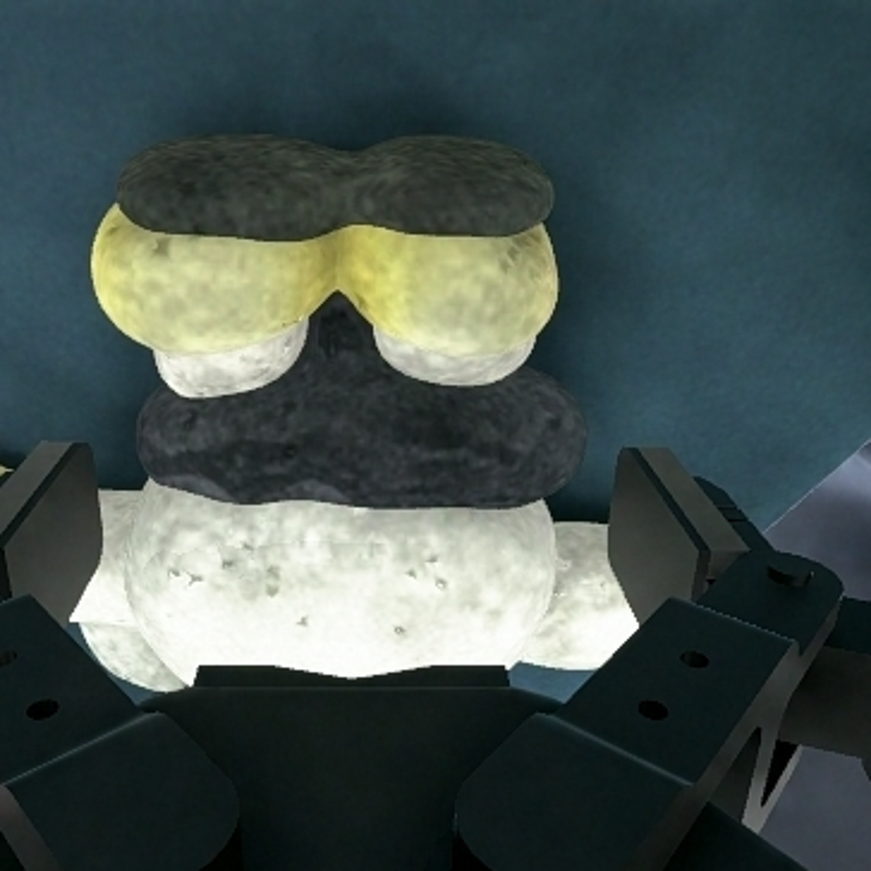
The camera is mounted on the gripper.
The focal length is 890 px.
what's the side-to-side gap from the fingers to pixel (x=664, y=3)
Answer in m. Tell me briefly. 0.050 m to the right to line up with pixel (x=664, y=3).
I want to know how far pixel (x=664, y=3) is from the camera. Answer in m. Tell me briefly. Maybe 0.144 m.
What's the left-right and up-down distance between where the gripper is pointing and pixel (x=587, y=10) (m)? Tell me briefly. Shift 0.038 m to the right and 0.074 m up.
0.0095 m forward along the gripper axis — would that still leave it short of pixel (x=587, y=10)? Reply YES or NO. YES
